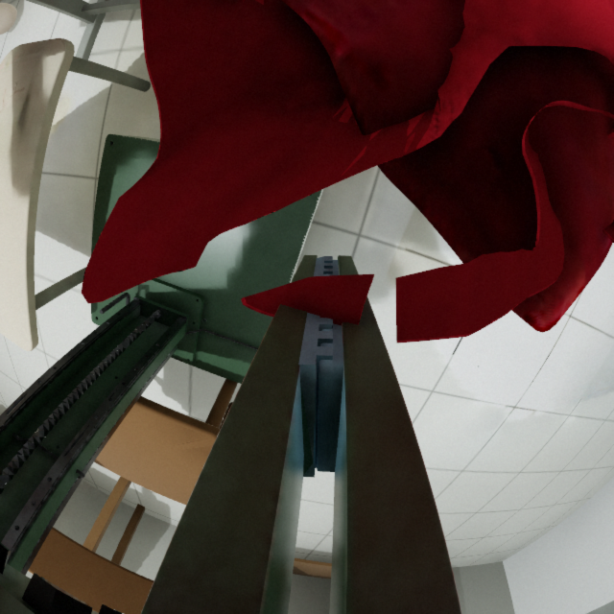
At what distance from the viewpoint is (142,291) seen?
64.6cm

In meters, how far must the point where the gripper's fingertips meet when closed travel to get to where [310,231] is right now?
0.776

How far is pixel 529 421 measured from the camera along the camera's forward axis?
108.0cm

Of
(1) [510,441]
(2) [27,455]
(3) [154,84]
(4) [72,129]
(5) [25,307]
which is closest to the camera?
(3) [154,84]

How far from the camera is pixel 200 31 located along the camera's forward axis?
5.6cm

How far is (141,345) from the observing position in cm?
54.6

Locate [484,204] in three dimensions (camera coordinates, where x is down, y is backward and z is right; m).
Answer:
(-0.023, -0.059, 0.040)

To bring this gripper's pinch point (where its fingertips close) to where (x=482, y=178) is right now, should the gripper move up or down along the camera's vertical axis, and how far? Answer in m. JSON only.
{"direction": "up", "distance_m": 0.026}

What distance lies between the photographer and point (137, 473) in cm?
67.8

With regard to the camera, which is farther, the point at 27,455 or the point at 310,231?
the point at 310,231

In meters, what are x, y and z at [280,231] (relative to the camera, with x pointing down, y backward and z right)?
(-0.147, -0.582, -0.052)

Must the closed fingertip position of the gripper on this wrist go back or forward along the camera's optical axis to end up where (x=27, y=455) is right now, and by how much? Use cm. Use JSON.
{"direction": "forward", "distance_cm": 15.6}

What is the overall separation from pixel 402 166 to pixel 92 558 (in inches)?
36.78

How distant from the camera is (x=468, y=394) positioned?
1.027 metres

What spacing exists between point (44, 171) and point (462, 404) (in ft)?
6.127

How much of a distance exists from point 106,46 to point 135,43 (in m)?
0.131

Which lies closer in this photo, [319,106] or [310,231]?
[319,106]

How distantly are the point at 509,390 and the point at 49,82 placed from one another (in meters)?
1.612

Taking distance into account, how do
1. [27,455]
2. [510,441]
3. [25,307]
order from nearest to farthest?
1. [27,455]
2. [25,307]
3. [510,441]

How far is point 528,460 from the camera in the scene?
120.3 centimetres

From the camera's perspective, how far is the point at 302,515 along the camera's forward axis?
1.489 metres

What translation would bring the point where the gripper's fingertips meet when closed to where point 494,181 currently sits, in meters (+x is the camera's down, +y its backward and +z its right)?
(-0.026, 0.027, 0.036)

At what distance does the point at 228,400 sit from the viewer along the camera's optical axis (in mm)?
696

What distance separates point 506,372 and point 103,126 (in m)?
1.672

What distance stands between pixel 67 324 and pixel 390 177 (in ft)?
4.810

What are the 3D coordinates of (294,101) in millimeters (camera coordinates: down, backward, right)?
(-60, -75, -4)
